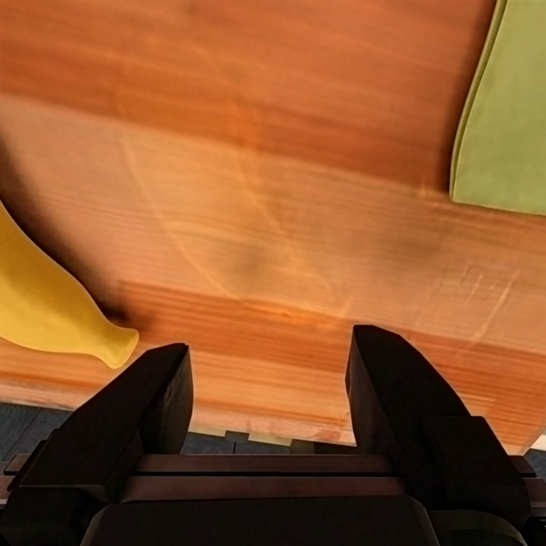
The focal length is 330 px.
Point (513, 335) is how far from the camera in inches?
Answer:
5.7 in
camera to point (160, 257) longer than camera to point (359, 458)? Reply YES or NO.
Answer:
YES
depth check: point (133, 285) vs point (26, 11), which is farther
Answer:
point (133, 285)
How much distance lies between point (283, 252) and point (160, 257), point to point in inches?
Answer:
1.9 in
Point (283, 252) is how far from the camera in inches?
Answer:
5.0 in
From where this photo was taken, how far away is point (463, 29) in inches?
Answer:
3.7 in
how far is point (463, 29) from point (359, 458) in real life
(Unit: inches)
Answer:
4.6 in
